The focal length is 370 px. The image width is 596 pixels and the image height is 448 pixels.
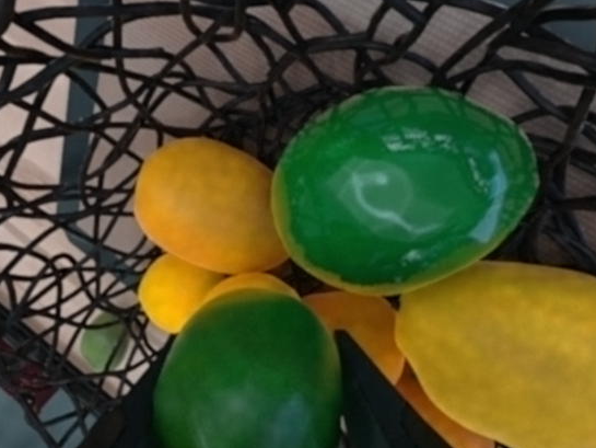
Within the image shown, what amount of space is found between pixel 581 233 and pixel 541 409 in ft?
0.240

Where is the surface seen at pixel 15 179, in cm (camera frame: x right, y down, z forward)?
(-24.6, -4.0, 28.6)

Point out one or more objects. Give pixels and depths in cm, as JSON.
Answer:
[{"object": "dark green fruit", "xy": [269, 378], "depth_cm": 9.0}, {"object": "yellow-orange fruit", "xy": [233, 225], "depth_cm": 15.0}]

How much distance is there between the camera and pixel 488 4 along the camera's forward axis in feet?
0.316

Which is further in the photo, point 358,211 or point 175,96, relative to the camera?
point 175,96

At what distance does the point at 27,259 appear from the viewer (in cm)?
33.7

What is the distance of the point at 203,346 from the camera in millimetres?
96

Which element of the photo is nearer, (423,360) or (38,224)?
(423,360)

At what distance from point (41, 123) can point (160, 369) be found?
0.772ft

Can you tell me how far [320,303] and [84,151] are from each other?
0.192m

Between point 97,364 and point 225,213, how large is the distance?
0.748 feet

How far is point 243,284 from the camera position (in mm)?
163

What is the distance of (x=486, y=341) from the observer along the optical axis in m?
0.124

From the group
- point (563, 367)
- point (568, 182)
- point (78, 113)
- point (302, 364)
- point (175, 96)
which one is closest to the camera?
point (302, 364)

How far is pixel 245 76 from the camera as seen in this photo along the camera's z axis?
0.177m

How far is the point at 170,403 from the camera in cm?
9.0

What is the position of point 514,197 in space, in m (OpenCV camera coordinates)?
(0.057, -0.008, 0.108)

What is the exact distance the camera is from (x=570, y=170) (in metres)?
0.156
